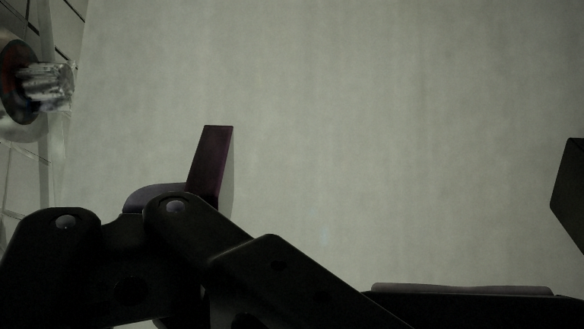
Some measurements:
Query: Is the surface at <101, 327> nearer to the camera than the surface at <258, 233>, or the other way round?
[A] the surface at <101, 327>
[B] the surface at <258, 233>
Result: [A] the surface at <101, 327>
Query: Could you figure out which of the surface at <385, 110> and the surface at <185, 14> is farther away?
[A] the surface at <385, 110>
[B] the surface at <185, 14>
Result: [A] the surface at <385, 110>
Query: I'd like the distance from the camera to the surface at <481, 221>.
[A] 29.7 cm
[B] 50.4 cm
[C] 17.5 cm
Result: [A] 29.7 cm
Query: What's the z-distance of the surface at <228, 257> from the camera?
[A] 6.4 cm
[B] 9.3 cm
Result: [B] 9.3 cm
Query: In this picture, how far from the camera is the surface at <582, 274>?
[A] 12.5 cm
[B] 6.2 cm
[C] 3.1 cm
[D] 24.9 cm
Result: [D] 24.9 cm
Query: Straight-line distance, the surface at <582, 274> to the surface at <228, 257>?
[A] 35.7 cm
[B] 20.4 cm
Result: [B] 20.4 cm
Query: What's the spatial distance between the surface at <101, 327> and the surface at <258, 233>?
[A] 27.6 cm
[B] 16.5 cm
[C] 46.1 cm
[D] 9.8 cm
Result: [B] 16.5 cm
